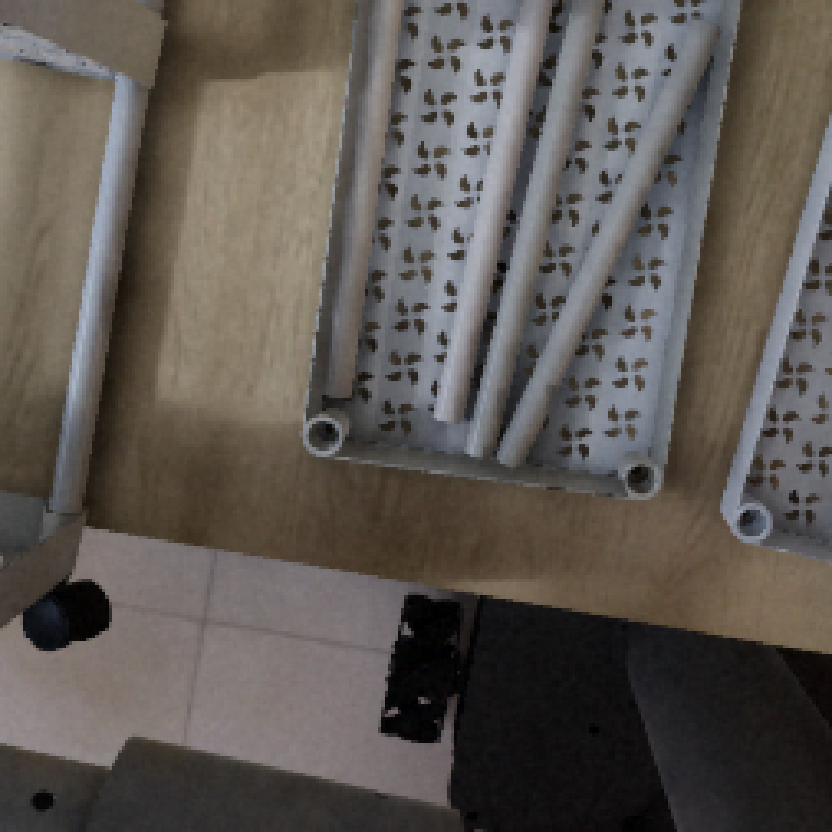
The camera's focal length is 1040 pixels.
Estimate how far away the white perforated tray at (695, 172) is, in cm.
56.3
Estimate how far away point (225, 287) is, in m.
0.584
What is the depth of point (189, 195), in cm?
57.8
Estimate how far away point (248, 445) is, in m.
0.595
